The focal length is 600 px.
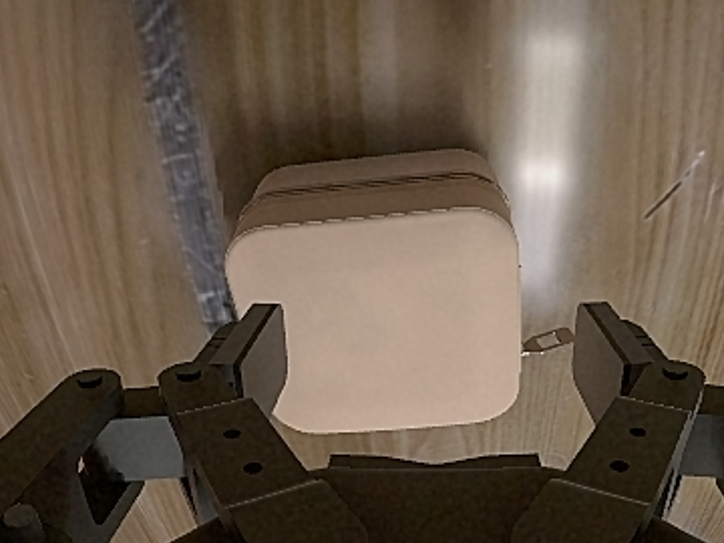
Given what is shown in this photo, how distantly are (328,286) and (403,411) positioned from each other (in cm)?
6.3

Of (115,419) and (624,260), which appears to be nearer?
(115,419)

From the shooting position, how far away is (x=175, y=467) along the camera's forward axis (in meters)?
0.108

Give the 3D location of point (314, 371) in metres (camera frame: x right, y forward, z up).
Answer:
(-0.017, 0.217, -0.036)

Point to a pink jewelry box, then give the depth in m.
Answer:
(338,244), 0.188 m

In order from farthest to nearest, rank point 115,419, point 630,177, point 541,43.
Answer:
point 630,177 > point 541,43 > point 115,419

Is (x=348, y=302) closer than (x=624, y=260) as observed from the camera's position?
Yes

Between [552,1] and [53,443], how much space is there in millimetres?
198

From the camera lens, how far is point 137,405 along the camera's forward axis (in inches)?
4.22

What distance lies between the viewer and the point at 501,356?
210 millimetres

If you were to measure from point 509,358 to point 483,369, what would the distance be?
1.0cm

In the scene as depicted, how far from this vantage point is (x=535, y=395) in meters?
0.291

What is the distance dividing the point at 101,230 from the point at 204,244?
1.94 inches

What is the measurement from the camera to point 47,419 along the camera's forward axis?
9.1 cm

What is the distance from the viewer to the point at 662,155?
0.715ft

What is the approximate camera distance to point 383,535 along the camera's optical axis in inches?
2.75

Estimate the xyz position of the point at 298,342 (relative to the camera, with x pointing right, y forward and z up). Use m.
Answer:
(-0.022, 0.210, -0.025)

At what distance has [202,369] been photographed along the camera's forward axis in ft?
0.366
